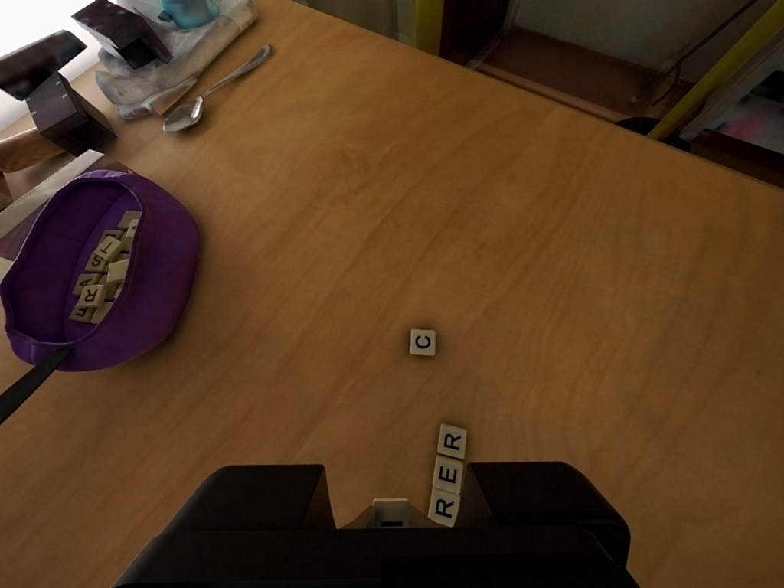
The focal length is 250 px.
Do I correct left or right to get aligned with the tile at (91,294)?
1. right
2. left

2

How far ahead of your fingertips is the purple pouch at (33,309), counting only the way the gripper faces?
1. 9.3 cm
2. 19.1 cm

1

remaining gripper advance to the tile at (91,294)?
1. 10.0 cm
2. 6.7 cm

1

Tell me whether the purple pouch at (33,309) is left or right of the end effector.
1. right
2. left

2

